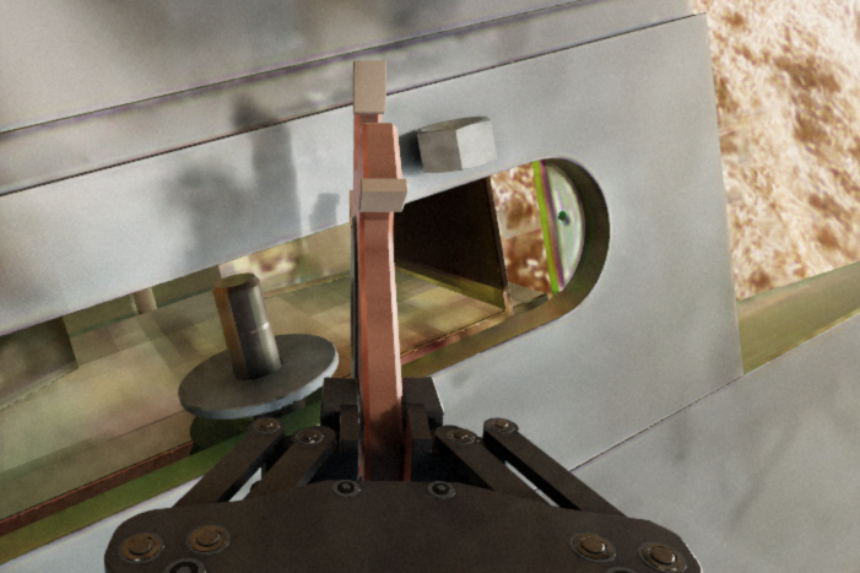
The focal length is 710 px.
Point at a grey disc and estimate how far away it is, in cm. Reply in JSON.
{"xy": [198, 392], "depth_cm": 36.1}
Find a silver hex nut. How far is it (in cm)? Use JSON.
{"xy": [443, 152], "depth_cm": 31.6}
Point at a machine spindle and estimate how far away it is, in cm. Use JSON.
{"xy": [250, 355], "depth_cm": 35.9}
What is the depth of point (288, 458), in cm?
13.9
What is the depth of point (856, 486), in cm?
53.4
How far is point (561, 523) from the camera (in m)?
0.116
